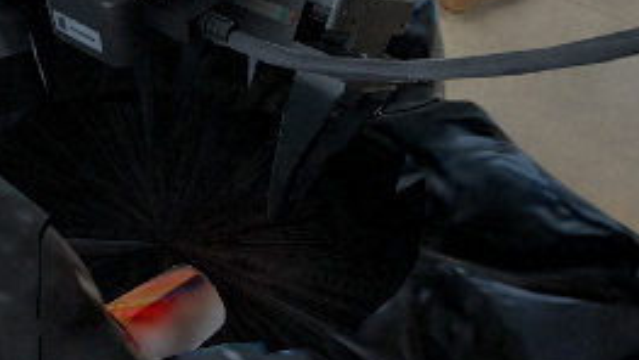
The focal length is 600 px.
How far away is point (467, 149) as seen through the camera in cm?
31.3

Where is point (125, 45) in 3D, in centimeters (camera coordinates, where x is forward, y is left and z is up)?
(19.1, 6.4, 4.4)

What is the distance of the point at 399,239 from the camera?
1.298 feet

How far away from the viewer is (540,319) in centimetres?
25.2

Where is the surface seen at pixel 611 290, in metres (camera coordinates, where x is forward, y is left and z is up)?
(0.256, -0.105, -0.044)

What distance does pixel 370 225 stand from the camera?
404mm

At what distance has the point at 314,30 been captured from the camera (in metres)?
0.238

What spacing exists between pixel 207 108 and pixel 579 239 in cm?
30.4

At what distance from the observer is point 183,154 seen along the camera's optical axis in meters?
0.457

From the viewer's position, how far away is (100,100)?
0.496 m

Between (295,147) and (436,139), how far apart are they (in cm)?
10.2

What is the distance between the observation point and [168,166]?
44.6cm

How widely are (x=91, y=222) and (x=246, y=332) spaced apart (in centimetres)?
14.1

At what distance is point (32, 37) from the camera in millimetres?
460

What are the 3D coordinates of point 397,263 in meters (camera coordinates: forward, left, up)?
(0.390, -0.044, -0.054)
